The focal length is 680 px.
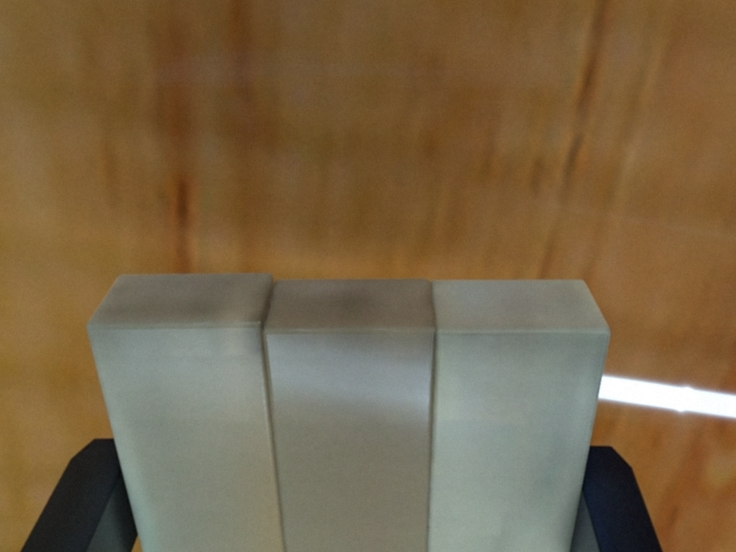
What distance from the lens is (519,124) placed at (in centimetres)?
16.0

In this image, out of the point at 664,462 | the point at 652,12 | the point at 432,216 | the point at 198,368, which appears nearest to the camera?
the point at 198,368

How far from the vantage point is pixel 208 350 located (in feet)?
0.31

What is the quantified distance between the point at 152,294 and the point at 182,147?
2.86 inches

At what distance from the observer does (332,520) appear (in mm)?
111

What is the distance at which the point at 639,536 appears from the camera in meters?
0.10

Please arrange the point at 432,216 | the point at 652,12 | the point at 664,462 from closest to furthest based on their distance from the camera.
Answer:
the point at 652,12
the point at 432,216
the point at 664,462

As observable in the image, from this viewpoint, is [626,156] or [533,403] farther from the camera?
[626,156]

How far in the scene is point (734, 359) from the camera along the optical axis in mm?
192

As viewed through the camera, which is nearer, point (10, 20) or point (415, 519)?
point (415, 519)

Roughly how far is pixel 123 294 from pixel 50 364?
111 millimetres

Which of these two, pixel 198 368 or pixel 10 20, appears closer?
pixel 198 368

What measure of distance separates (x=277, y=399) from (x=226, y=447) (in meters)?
0.01

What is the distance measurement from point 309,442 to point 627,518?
0.161ft

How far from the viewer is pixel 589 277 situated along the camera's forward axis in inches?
7.07

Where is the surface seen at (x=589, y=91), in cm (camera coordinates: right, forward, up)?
(5.1, 15.7, 4.2)

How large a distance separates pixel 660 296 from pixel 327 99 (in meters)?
0.10

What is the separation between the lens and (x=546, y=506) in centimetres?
10.9

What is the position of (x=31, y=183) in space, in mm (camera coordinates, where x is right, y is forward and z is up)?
(-82, 168, 23)

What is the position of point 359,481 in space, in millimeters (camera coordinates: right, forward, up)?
(-1, 107, -32)

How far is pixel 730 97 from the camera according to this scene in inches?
6.19

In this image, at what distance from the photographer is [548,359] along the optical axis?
0.10 m

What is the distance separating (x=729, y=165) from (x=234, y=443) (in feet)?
0.44
